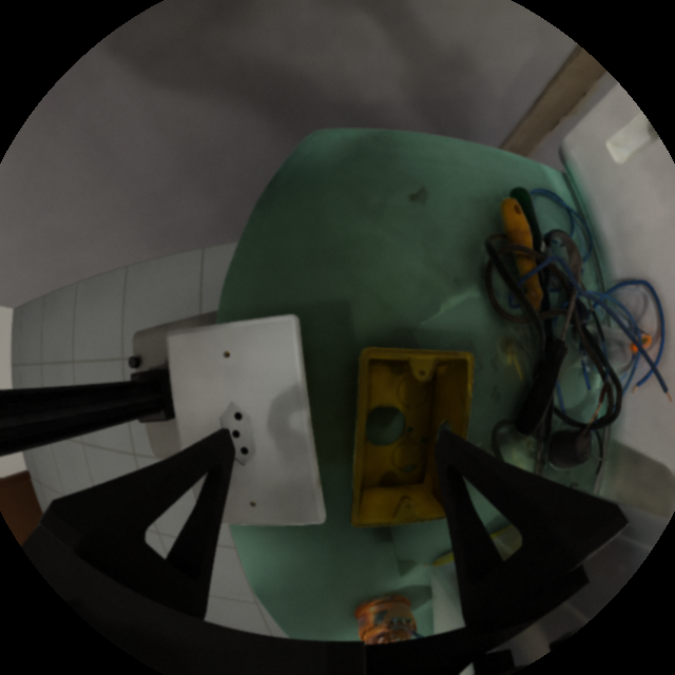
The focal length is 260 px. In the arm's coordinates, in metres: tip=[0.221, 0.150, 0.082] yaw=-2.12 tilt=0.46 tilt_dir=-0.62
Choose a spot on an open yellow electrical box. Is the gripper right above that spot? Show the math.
Open yellow electrical box: pixel (381, 372)
Where the gripper would land: (331, 409)
Gap right in the image ≈ 0.034 m
Gap up in the image ≈ 0.025 m
Image right, in the arm's axes = (cos(yaw), sin(yaw)) = (cos(-2.12), sin(-2.12)) = (-0.522, -0.853)
Image up, in the arm's axes = (-sin(yaw), cos(yaw)) = (0.853, -0.522)
Move = gap right × image right + gap up × image up = 0.034 × (-0.522, -0.853) + 0.025 × (0.853, -0.522) = (0.004, -0.042) m
Target = tip + move = (0.221, 0.150) + (0.004, -0.042) = (0.225, 0.108) m
Distance to move = √(0.004² + (-0.042)²) = 0.042 m
Lined up (within 0.02 m)? 0.042 ≥ 0.02, so no
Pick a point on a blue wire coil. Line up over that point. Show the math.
Blue wire coil: pixel (555, 197)
Where the gripper would land: (331, 409)
Gap right in the image ≈ 0.249 m
Gap up in the image ≈ 0.206 m
Image right, in the arm's axes = (cos(yaw), sin(yaw)) = (cos(-2.12), sin(-2.12)) = (-0.522, -0.853)
Image up, in the arm's axes = (-sin(yaw), cos(yaw)) = (0.853, -0.522)
Move = gap right × image right + gap up × image up = 0.249 × (-0.522, -0.853) + 0.206 × (0.853, -0.522) = (0.046, -0.320) m
Target = tip + move = (0.221, 0.150) + (0.046, -0.320) = (0.267, -0.170) m
Distance to move = √(0.046² + (-0.320)²) = 0.323 m
Lined up before the move (within 0.02 m)? 0.323 ≥ 0.02, so no
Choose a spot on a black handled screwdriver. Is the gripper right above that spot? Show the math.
Black handled screwdriver: pixel (534, 397)
Where the gripper would land: (331, 409)
Gap right in the image ≈ 0.156 m
Gap up in the image ≈ 0.002 m
Image right, in the arm's axes = (cos(yaw), sin(yaw)) = (cos(-2.12), sin(-2.12)) = (-0.522, -0.853)
Image up, in the arm's axes = (-sin(yaw), cos(yaw)) = (0.853, -0.522)
Move = gap right × image right + gap up × image up = 0.156 × (-0.522, -0.853) + 0.002 × (0.853, -0.522) = (-0.080, -0.134) m
Target = tip + move = (0.221, 0.150) + (-0.080, -0.134) = (0.141, 0.016) m
Distance to move = √((-0.080)² + (-0.134)²) = 0.156 m
Lined up (within 0.02 m)? 0.156 ≥ 0.02, so no
